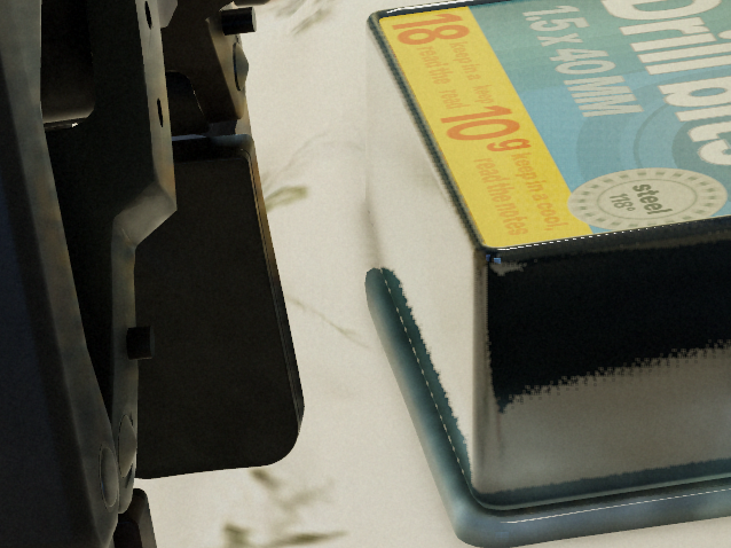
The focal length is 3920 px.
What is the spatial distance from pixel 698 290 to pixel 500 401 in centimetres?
2.7

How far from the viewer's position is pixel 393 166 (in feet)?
1.718

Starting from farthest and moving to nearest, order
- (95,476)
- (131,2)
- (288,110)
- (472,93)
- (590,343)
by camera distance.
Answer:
(288,110) > (472,93) > (590,343) > (131,2) > (95,476)

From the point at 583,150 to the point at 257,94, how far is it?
0.359 feet

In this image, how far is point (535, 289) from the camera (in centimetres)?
46.6

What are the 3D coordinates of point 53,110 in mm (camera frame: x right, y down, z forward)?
(-28, -15, 354)

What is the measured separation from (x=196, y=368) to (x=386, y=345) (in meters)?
0.093

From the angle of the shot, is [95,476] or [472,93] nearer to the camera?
[95,476]

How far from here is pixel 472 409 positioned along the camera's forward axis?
0.473 metres

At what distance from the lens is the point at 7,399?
0.311 metres

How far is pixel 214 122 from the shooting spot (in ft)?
1.388

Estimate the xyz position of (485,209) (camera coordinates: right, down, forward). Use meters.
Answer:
(0.015, -0.008, 0.477)

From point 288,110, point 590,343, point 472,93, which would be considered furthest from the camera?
point 288,110

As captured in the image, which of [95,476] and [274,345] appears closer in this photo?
[95,476]

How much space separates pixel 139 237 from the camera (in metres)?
0.349

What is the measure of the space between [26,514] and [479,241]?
15.8 cm

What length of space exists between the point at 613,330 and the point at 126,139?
13.9cm

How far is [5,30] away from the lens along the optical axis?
0.304 m

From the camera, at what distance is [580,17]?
0.535 meters

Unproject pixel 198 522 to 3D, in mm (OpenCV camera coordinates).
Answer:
(-20, 30, 472)

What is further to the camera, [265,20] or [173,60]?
[265,20]

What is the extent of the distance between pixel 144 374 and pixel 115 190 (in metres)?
0.094

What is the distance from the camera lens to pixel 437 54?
20.74 inches
